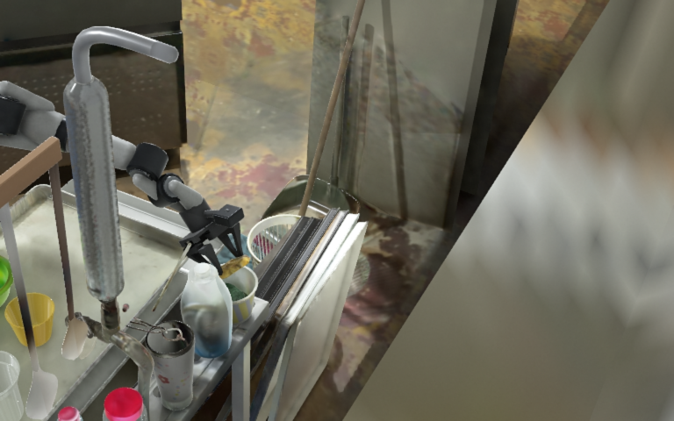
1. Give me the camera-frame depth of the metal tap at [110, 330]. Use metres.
Measured from the camera, the metal tap at [110, 330] is 1.65 metres away.
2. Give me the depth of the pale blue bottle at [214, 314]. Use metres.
Measured from the camera, the pale blue bottle at [214, 314] is 1.78 metres away.
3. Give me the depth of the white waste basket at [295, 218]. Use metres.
Measured from the camera, the white waste basket at [295, 218] is 2.98 metres away.
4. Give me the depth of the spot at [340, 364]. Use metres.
Measured from the camera, the spot at [340, 364] is 2.87 metres away.
